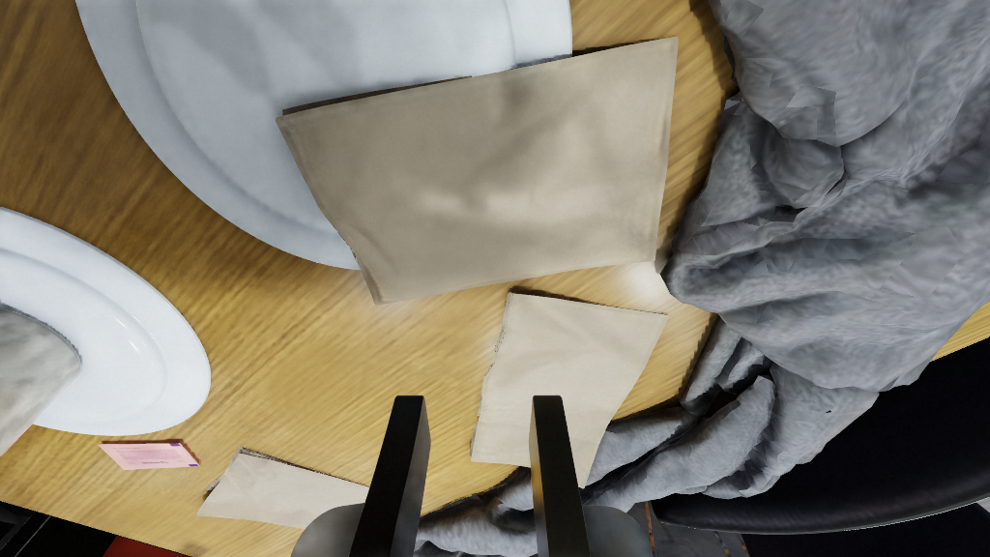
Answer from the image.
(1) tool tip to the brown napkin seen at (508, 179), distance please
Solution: 109 mm
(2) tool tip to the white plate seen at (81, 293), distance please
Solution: 239 mm
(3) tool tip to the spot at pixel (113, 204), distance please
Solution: 212 mm
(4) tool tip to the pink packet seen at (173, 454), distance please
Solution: 326 mm
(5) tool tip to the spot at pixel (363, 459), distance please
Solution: 258 mm
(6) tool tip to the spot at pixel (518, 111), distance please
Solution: 121 mm
